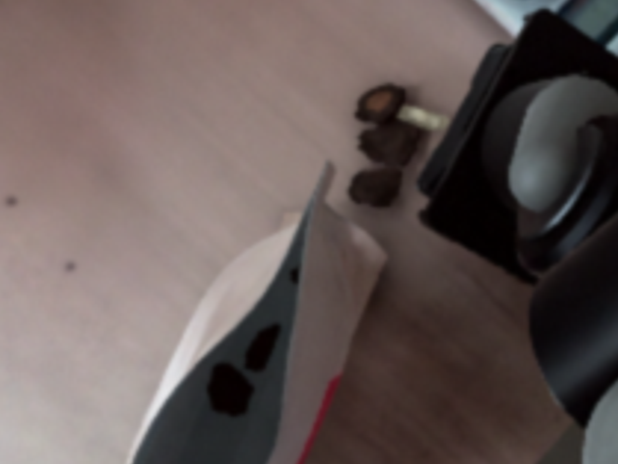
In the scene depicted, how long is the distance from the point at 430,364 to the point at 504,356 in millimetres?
37

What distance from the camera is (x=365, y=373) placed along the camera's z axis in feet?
1.742

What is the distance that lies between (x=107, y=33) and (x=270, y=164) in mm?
112

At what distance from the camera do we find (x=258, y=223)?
1.807 ft

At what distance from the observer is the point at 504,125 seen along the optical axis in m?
0.404

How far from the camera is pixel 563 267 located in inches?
11.18

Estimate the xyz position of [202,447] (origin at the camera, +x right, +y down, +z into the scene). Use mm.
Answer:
(-49, 101, 503)

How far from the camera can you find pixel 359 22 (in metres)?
0.559

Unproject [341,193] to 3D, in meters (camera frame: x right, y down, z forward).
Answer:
(0.017, -0.020, 0.546)

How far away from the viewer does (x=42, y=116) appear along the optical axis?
0.577m

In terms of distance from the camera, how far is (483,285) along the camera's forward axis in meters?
0.528

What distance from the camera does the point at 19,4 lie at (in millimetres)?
589

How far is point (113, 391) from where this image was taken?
550 millimetres

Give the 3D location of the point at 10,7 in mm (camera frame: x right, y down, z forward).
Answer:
(-155, -118, 589)
